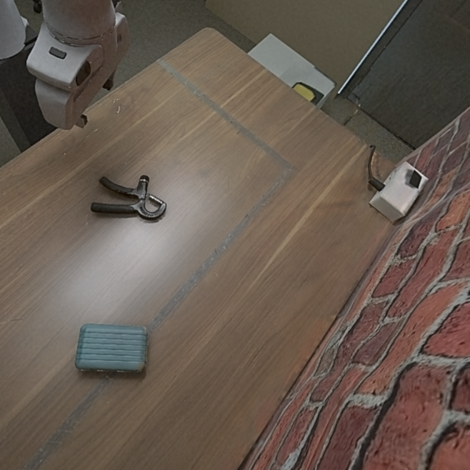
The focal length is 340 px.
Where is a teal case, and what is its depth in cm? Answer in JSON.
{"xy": [113, 351], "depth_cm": 57.6}
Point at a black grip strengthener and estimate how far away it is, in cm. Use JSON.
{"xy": [142, 187], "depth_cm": 73.3}
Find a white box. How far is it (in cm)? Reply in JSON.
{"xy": [398, 198], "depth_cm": 78.9}
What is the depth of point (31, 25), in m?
2.030
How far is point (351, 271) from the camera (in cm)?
75.2
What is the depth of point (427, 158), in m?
0.999
